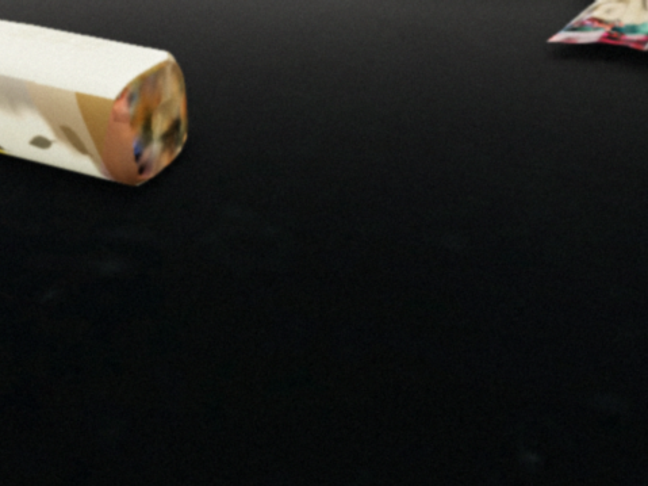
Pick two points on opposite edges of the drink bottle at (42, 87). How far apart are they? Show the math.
Physical span ≈ 6.8 cm
Edges: (28, 159), (54, 30)
Span in the image = sqrt((54 - 28)^2 + (159 - 30)^2) = 132 px
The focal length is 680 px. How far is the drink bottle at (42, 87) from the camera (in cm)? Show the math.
Depth = focal length * physical span / span in the image = 680 * 6.8 / 132 = 35.0 cm
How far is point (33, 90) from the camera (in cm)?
32.7
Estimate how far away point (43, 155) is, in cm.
35.1
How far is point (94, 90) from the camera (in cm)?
31.5
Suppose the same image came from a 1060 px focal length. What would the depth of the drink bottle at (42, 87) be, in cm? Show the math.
Depth = focal length * physical span / span in the image = 1060 * 6.8 / 132 = 54.6 cm
